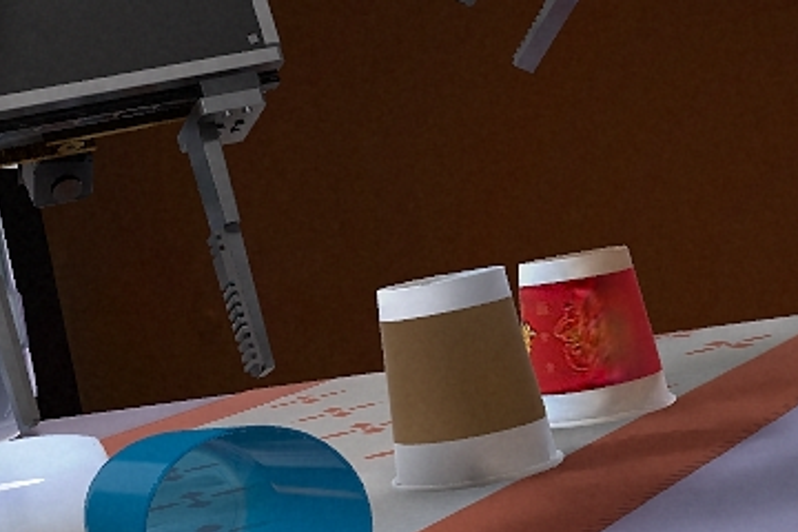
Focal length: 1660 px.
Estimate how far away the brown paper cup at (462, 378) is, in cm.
67.2
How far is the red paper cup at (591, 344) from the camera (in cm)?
78.7
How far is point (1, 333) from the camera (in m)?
0.580
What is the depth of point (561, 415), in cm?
78.8
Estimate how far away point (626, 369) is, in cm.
78.0
